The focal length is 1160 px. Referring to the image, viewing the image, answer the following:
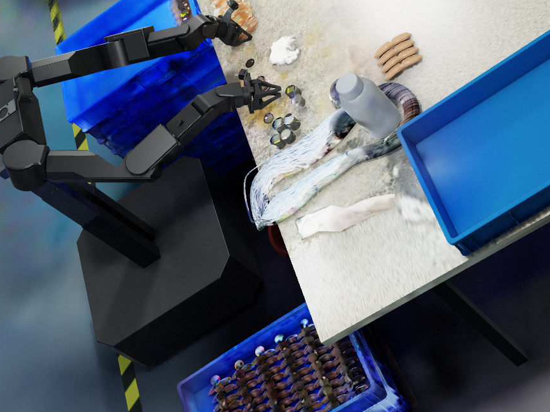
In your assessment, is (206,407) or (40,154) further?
(206,407)

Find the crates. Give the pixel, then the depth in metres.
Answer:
(395,404), 3.609 metres

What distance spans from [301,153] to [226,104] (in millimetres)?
280

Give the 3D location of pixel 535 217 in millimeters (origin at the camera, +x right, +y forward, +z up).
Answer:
(651, 2920, -30)

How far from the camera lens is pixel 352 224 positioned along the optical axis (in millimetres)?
3221

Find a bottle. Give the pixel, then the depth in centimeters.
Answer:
(383, 110), 322.8 centimeters

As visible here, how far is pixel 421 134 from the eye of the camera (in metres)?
3.20

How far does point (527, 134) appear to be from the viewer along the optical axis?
119.45 inches

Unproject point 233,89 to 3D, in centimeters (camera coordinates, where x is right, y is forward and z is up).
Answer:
(-12.3, 349.2, 34.9)

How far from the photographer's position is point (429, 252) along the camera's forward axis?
119.93 inches

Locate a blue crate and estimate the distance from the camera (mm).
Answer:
[542,157], 2978 mm

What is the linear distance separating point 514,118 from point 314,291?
0.71 metres

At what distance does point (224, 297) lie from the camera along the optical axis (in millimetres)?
4119

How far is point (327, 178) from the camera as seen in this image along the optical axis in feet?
10.93

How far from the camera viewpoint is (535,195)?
284.7 centimetres

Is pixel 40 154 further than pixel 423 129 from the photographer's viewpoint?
Yes

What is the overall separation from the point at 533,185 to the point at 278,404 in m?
1.20

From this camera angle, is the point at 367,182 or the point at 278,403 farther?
the point at 278,403

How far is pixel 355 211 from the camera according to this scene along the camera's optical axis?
3.23m

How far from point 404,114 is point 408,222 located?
33.4 centimetres
